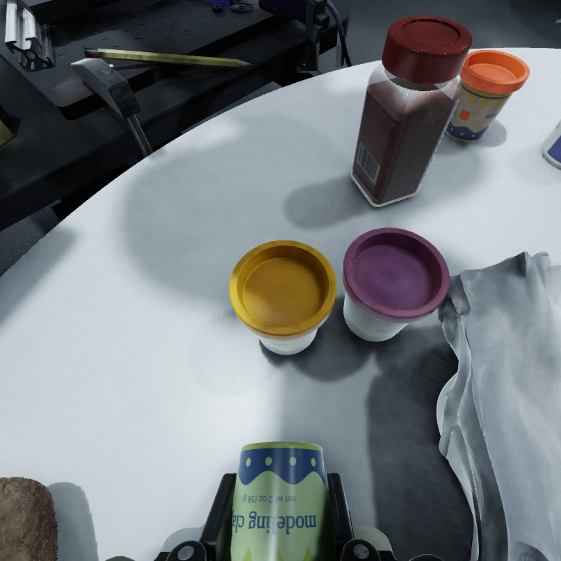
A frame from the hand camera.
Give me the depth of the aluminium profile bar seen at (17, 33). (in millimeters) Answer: I'd say 298 mm.
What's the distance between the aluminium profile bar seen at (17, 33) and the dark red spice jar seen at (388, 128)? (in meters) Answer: Close to 0.360 m.
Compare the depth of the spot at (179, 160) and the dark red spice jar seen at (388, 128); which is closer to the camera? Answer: The dark red spice jar seen at (388, 128), I think.
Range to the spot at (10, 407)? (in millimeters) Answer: Its depth is about 182 mm.
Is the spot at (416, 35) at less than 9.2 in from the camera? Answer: Yes.
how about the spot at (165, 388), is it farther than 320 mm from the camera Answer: No.
